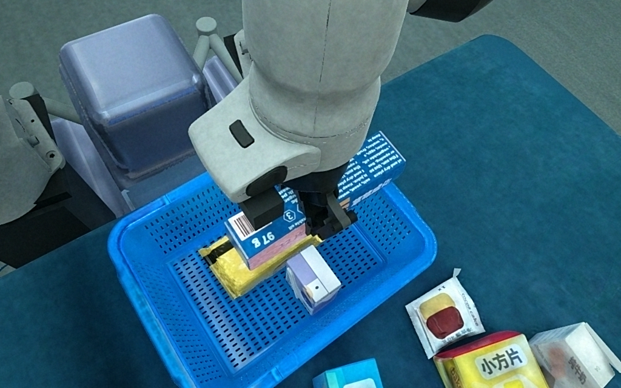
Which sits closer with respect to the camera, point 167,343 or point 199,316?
point 167,343

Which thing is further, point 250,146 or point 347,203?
point 347,203

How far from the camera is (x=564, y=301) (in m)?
0.623

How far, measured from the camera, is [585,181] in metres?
0.718

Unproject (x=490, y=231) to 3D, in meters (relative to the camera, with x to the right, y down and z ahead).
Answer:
(0.287, 0.059, 0.666)

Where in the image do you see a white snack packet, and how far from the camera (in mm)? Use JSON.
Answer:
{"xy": [456, 312], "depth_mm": 578}

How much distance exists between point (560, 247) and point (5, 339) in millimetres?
811

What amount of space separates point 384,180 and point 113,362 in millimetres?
422

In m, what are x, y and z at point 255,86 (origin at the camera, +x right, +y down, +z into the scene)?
(-0.034, -0.067, 0.262)

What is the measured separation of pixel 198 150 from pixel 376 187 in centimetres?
25.4

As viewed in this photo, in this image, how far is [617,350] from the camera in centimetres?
59.7

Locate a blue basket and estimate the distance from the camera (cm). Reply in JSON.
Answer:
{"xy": [144, 251], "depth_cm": 56.1}

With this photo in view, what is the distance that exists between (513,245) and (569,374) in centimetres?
20.0

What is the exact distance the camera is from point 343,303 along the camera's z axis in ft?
1.865

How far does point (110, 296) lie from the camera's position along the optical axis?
0.584 meters

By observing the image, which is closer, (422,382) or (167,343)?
(167,343)

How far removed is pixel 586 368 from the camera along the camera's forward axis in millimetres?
484

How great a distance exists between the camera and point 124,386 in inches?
21.13

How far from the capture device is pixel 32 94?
36.10 inches
